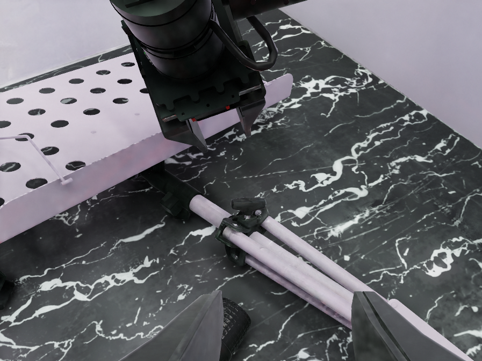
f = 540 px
fingertip-to-surface at (479, 306) lateral offset:
right by 0.196 m
gripper approach distance the surface at (479, 306):
0.199 m
the surface at (246, 67) side relative to gripper (left/right):
left
the surface at (246, 67) approach-axis distance ahead of gripper:
0.266 m
